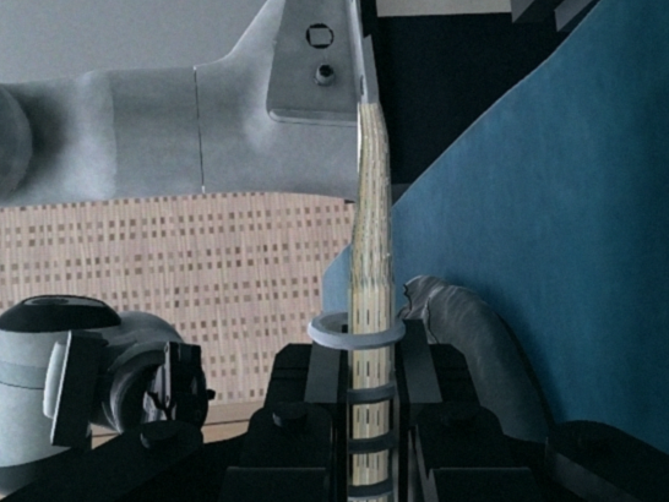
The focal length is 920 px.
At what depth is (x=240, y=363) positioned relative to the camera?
1.578 meters

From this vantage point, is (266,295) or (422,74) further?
(266,295)

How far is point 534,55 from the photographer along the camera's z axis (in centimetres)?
76.9

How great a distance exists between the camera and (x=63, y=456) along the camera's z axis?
0.818 meters

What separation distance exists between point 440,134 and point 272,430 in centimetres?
63.8

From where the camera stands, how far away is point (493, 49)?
2.510ft

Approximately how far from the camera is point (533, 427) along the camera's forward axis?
40.0 centimetres

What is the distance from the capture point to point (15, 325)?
802mm

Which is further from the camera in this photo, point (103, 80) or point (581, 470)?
point (103, 80)

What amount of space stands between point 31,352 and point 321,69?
1.136ft

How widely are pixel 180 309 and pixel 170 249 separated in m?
0.105

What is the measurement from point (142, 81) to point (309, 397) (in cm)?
64.3

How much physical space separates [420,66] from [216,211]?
2.976 feet

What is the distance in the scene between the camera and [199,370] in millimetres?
679

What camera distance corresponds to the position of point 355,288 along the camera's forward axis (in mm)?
151

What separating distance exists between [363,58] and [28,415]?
418 mm

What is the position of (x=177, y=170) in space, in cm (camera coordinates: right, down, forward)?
(-12.8, -6.5, 75.1)

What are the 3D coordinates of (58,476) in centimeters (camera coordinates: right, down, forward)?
(-3.6, 2.9, 12.0)

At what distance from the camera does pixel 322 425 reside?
0.132 metres

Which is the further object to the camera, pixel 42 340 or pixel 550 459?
pixel 42 340

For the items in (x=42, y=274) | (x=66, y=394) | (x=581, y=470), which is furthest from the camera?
(x=42, y=274)

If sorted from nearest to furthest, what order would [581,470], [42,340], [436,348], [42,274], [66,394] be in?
[581,470] → [436,348] → [66,394] → [42,340] → [42,274]

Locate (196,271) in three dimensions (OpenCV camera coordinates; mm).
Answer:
(-238, 35, 1593)
